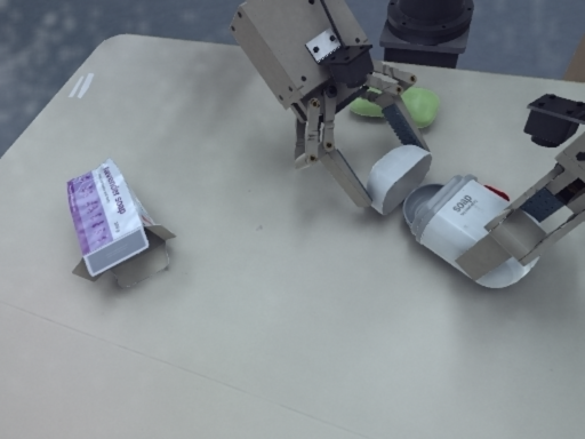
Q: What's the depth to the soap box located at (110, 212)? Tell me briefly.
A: 37.3 cm, roughly.
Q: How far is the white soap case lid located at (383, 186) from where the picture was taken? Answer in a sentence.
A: I'd say 34.1 cm.
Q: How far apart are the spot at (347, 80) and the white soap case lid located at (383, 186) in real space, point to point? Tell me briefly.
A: Just about 9.0 cm.
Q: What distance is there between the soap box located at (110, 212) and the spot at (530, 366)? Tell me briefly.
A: 36.0 cm
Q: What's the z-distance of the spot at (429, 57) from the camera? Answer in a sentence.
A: I'd estimate 68.0 cm.
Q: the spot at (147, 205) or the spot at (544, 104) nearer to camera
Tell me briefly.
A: The spot at (544, 104), by the look of it.
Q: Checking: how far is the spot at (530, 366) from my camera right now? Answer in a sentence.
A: Its depth is about 29.1 cm.
